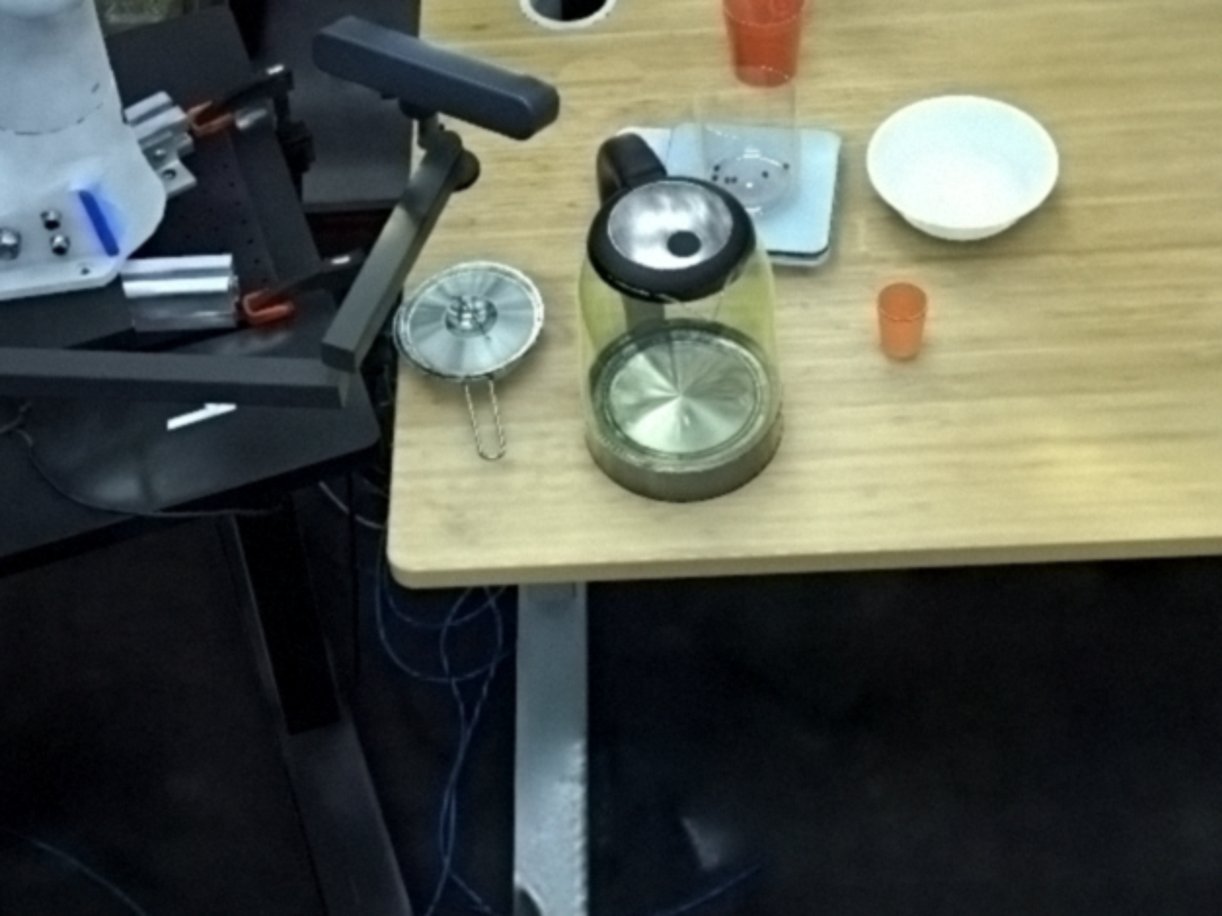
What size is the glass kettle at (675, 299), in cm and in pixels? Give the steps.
Real size ≈ 26.2 cm
Edge pixels: (668, 173), (688, 502)
Size in pixels = sqrt((688 - 668)^2 + (502 - 173)^2) = 330 px
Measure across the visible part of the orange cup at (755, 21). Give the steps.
Real size ≈ 7.1 cm
Edge pixels: (723, 17), (802, 27)
Size in pixels = sqrt((802 - 723)^2 + (27 - 17)^2) = 80 px
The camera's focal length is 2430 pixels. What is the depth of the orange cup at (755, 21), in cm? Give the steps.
Depth = focal length * real size / size in pixels = 2430 * 7.1 / 80 = 215.7 cm
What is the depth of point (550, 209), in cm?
210.9
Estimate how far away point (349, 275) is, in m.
2.04
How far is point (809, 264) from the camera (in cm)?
201.5
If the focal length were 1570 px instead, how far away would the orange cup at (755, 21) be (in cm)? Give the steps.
Depth = focal length * real size / size in pixels = 1570 * 7.1 / 80 = 139.3 cm
